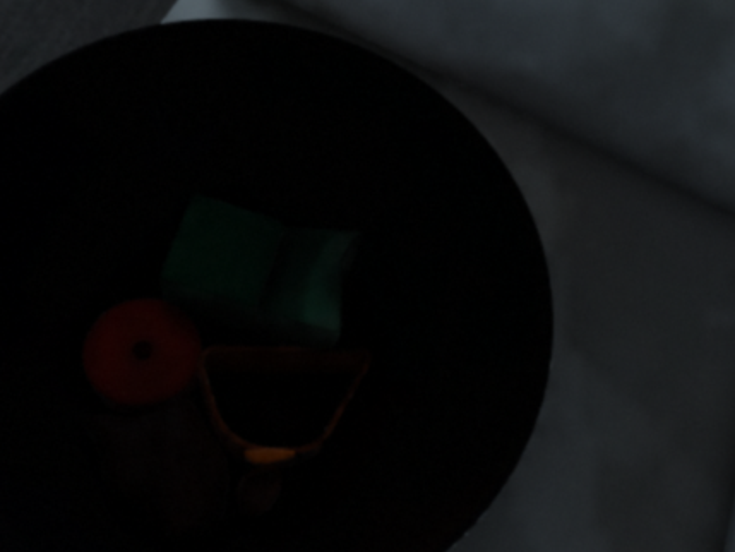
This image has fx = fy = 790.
<question>Which is at a greater distance from the camera, pixel (530, 158) or the green block at (227, 246)?</question>
<answer>Pixel (530, 158).</answer>
<question>Is it pixel (53, 544) or pixel (675, 319) that's closer to the camera?</question>
<answer>Pixel (53, 544).</answer>
<question>What is the depth value of pixel (98, 191)? In centimeters, please. Round it.</question>
<answer>26 centimetres.</answer>
<question>what is distance of pixel (367, 462) to the camera
In centimeters, please. Round it.</question>
<answer>25 centimetres.</answer>
<question>How far back from the lens is pixel (336, 93)? In centimeters, please. Round it.</question>
<answer>26 centimetres.</answer>
<question>From where this photo was taken, how far away is pixel (48, 482)? In centimeters, please. Round it.</question>
<answer>23 centimetres.</answer>
